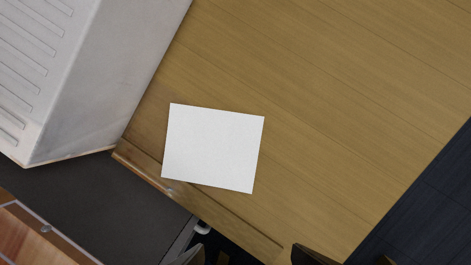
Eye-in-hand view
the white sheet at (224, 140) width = 139 mm
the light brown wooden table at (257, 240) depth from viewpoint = 282 mm
